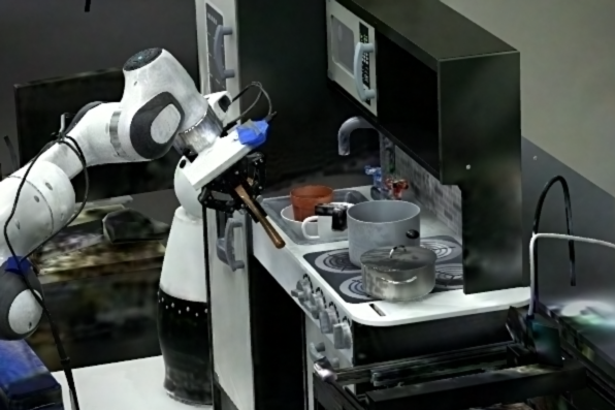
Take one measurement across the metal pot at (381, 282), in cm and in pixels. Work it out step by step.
Actual size ≈ 11.3 cm
Edge pixels: (362, 279), (435, 280)
Apparent size = √((435 − 362)² + (280 − 279)²) = 73 px
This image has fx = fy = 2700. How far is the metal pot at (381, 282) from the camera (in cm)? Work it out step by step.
Depth = focal length × actual size ÷ apparent size = 2700 × 11.3 ÷ 73 = 417.9 cm
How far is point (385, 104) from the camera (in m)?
4.390
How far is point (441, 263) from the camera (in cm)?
434.1
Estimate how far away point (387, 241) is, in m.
4.287
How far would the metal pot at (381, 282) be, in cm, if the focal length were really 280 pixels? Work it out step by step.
Depth = focal length × actual size ÷ apparent size = 280 × 11.3 ÷ 73 = 43.3 cm
